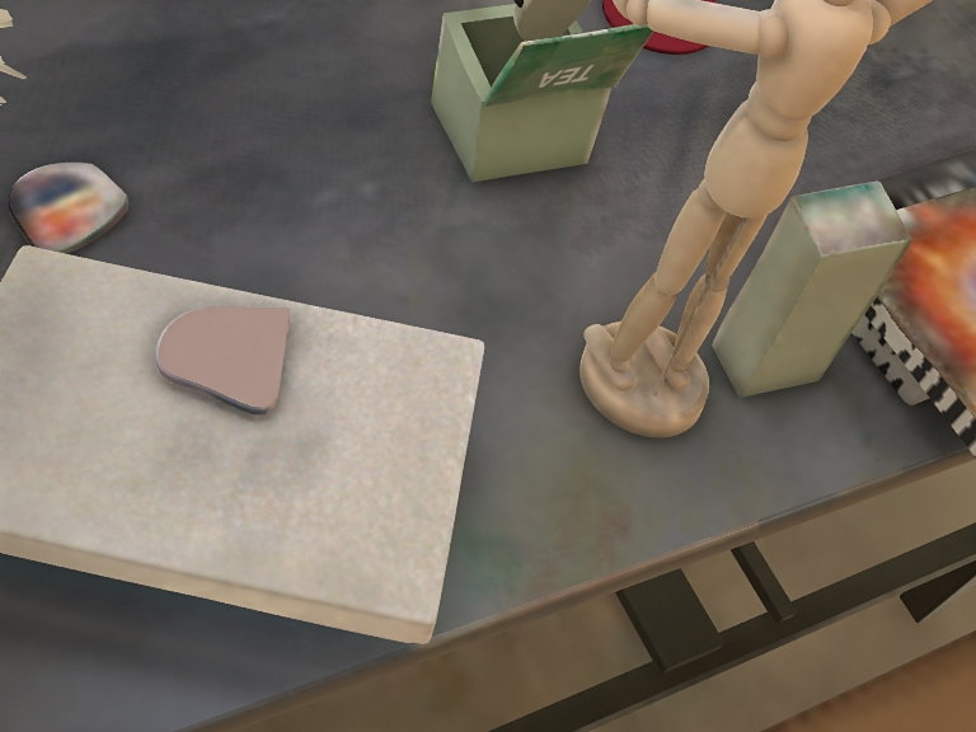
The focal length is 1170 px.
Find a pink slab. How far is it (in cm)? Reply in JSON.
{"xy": [240, 378], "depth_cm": 52.9}
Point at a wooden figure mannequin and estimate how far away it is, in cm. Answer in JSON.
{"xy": [643, 400], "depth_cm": 64.1}
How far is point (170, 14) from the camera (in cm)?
78.2
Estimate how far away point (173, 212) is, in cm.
69.0
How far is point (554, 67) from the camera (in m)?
0.644
